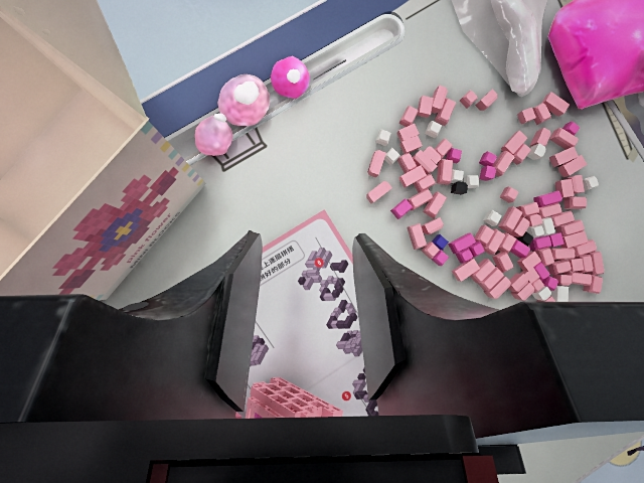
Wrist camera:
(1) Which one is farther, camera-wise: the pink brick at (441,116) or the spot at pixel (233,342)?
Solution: the pink brick at (441,116)
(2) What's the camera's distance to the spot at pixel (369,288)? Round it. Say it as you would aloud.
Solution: twelve centimetres
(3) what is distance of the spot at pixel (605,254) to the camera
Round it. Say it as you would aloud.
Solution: twenty-six centimetres
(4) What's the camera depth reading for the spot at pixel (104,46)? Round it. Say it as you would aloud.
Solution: thirteen centimetres
